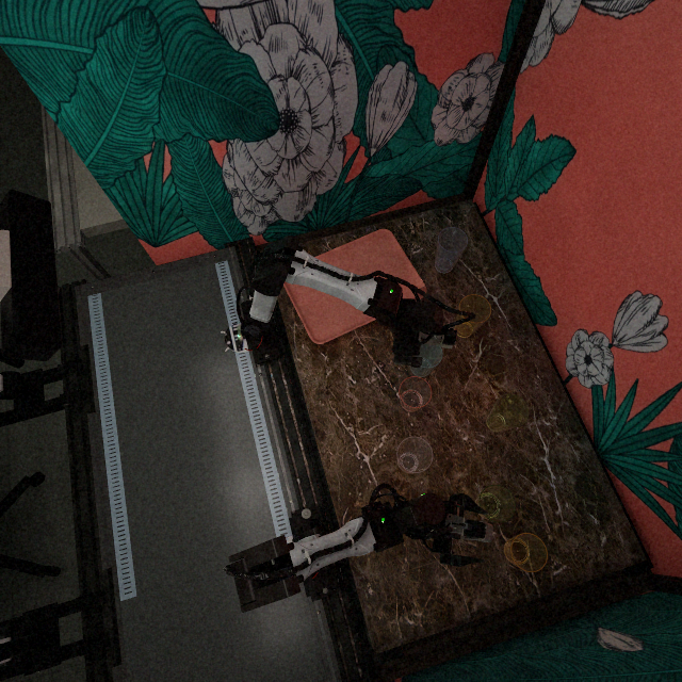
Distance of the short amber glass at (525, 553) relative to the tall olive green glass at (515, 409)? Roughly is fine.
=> About 0.3 m apart.
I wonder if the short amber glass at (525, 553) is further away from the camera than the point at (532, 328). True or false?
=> False
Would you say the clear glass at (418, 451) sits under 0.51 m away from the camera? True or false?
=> False
